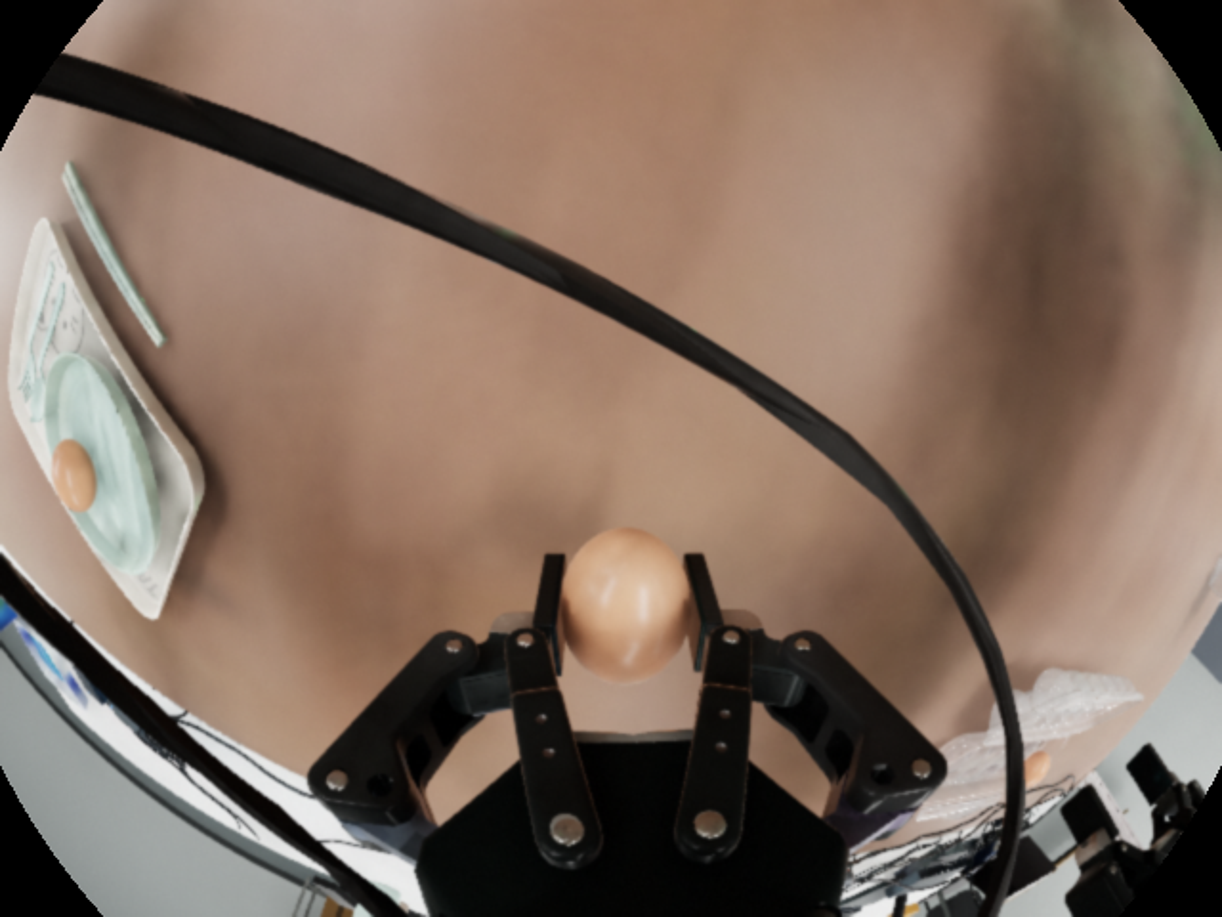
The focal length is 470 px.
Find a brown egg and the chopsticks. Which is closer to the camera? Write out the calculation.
Brown egg: pixel (648, 597), depth ≈ 12.7 cm
Chopsticks: pixel (136, 295), depth ≈ 17.4 cm
Depths: 12.7 < 17.4
Answer: brown egg
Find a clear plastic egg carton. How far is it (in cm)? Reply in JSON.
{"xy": [1041, 709], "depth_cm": 22.6}
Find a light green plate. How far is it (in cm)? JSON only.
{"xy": [130, 493], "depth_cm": 22.3}
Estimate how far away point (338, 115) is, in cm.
15.4
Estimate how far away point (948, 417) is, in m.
0.20
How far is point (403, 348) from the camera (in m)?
0.20
